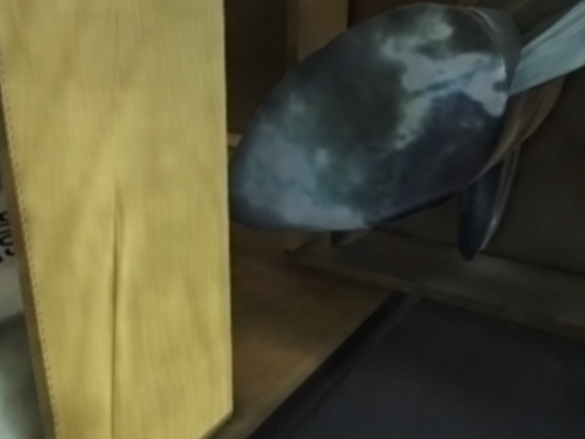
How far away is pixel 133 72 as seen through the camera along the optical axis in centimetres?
19.7

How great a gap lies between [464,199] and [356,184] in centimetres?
12.9

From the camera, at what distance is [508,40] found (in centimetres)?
27.9

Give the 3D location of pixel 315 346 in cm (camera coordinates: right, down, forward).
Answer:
(1.6, 9.2, 39.7)

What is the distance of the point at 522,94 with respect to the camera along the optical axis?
0.29m

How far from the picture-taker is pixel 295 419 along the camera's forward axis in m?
0.36

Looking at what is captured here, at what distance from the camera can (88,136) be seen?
186 mm

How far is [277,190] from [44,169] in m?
0.19

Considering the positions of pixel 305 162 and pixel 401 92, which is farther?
pixel 305 162

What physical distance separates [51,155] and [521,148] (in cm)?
40.0

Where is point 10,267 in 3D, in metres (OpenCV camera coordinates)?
(-0.109, 0.019, 0.207)

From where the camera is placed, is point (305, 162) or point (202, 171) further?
point (305, 162)

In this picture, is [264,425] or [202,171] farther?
[264,425]

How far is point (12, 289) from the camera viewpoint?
225mm

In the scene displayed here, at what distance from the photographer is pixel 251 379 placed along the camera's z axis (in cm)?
35.8

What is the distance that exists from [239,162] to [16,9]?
20.6cm

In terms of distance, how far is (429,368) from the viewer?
388mm
